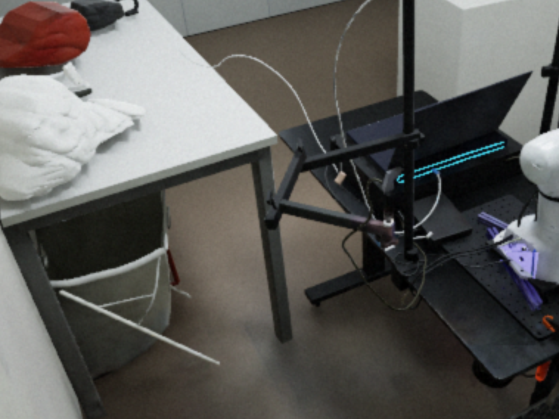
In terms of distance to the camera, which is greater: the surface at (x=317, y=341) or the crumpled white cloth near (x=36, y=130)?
surface at (x=317, y=341)
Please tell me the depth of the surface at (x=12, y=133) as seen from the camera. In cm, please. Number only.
172
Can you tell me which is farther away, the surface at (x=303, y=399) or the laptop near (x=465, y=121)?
surface at (x=303, y=399)
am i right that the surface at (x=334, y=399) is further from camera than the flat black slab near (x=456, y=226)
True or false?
true
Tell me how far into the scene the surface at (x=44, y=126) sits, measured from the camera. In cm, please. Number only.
172
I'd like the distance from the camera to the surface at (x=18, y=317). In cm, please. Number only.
146
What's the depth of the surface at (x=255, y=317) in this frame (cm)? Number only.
261
